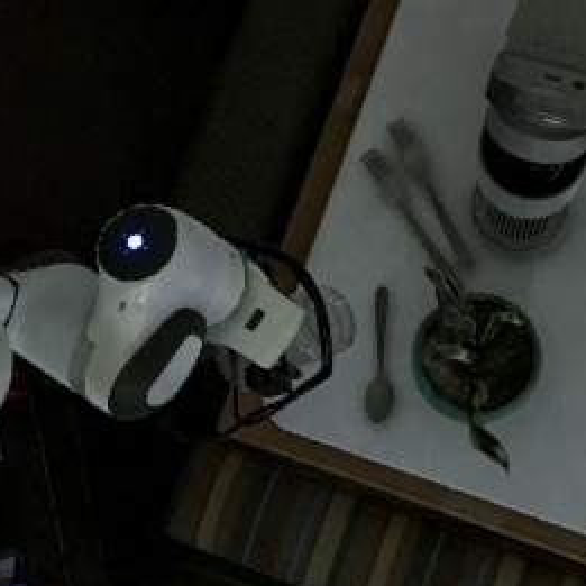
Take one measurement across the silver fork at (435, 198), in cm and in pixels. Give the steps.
Real size ~ 19.6 cm
Opposite edges: (395, 122), (473, 269)
Size in the image = sqrt((473 - 395)**2 + (269 - 122)**2) = 166 px
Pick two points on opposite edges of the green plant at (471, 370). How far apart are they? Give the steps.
Real size ~ 13.6 cm
Opposite edges: (411, 351), (533, 391)
Size in the image = sqrt((533 - 411)**2 + (391 - 351)**2) = 128 px
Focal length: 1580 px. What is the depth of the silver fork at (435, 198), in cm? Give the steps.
Depth = focal length * real size / size in the image = 1580 * 19.6 / 166 = 186.6 cm
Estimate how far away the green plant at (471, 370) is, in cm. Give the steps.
Depth = focal length * real size / size in the image = 1580 * 13.6 / 128 = 167.9 cm
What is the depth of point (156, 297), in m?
1.294
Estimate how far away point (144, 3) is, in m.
2.163
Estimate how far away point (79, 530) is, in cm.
172.5
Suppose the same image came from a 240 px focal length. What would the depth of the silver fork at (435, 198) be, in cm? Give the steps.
Depth = focal length * real size / size in the image = 240 * 19.6 / 166 = 28.3 cm
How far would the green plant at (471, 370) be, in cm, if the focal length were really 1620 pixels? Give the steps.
Depth = focal length * real size / size in the image = 1620 * 13.6 / 128 = 172.1 cm
